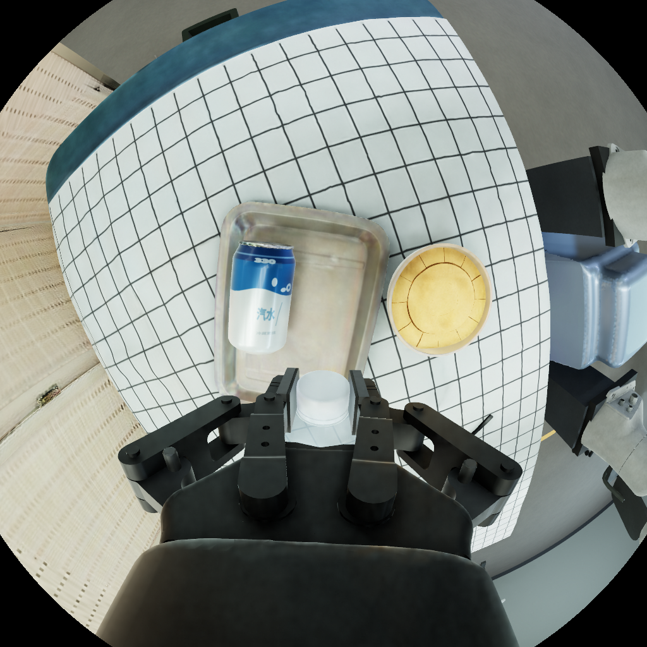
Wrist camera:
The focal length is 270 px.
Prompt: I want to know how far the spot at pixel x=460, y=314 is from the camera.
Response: 0.256 m

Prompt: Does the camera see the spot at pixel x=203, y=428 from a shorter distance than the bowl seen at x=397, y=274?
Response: yep

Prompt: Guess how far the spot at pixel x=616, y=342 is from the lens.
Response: 0.293 m

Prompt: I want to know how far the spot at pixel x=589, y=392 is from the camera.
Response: 0.385 m

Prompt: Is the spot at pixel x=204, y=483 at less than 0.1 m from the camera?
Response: yep

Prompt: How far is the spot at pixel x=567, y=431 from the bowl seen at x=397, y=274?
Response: 0.649 m

